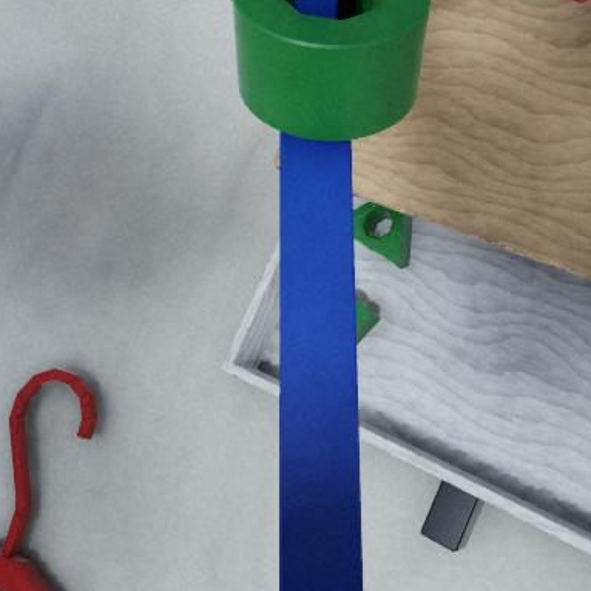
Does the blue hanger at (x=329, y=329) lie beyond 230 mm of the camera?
No.
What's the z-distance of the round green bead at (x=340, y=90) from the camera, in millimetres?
92
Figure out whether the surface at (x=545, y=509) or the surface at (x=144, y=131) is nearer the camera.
surface at (x=545, y=509)
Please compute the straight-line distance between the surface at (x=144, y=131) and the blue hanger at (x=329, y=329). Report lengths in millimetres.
332
